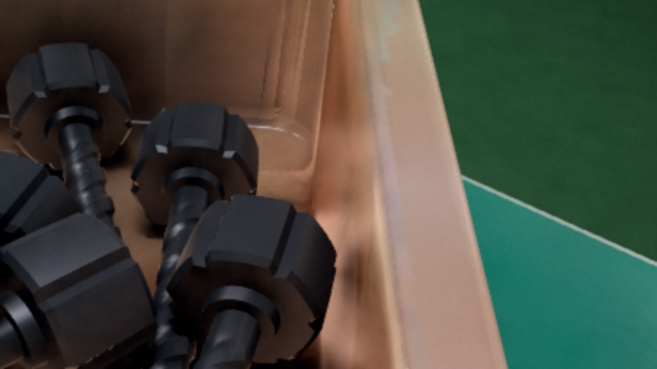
Q1. What's the distance between the black knobbed rod at pixel (61, 320) and the surface at (519, 186), in centimeters?
A1. about 134.2 cm

Q2. Compare the depth of the black knobbed rod at pixel (61, 320) and the surface at (519, 186). Which is farther?
A2. the surface at (519, 186)

Q3. I'd like to know the distance between the surface at (281, 218) and the surface at (367, 253). I need it in centimeters.
A3. about 2.1 cm

Q4. Can you tell me whether the surface at (537, 127) or the surface at (6, 252) is closer to the camera?
A4. the surface at (6, 252)

Q5. Next: the surface at (367, 253) or the surface at (272, 130), which is closer to the camera?
A5. the surface at (367, 253)

